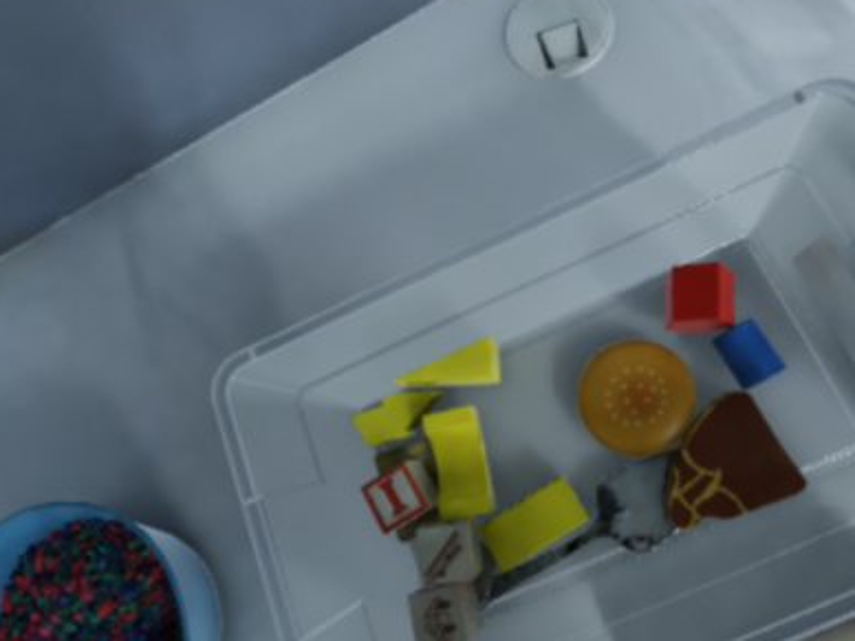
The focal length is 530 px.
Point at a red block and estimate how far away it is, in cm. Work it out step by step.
Position in the image: (712, 305)
Edge pixels: (665, 297), (733, 297)
Apparent size = 733 - 665 = 68 px
True size ≈ 3.8 cm
Distance from the camera = focal length * true size / apparent size = 530 * 3.8 / 68 = 29.6 cm
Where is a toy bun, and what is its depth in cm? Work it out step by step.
Position in the image: (635, 408)
Edge pixels: (577, 397), (695, 397)
Apparent size = 695 - 577 = 118 px
True size ≈ 6.9 cm
Distance from the camera = focal length * true size / apparent size = 530 * 6.9 / 118 = 31.0 cm
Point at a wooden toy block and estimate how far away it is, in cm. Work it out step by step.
Position in the image: (444, 562)
Edge pixels: (418, 555), (479, 548)
Apparent size = sqrt((479 - 418)^2 + (555 - 548)^2) = 61 px
True size ≈ 3.5 cm
Distance from the camera = focal length * true size / apparent size = 530 * 3.5 / 61 = 30.4 cm
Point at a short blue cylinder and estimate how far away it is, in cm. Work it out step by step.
Position in the image: (750, 346)
Edge pixels: (731, 328), (766, 380)
Apparent size = sqrt((766 - 731)^2 + (380 - 328)^2) = 63 px
True size ≈ 3.4 cm
Distance from the camera = focal length * true size / apparent size = 530 * 3.4 / 63 = 28.6 cm
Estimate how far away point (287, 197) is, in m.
0.403
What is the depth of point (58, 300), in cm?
41.6
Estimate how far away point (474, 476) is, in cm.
31.7
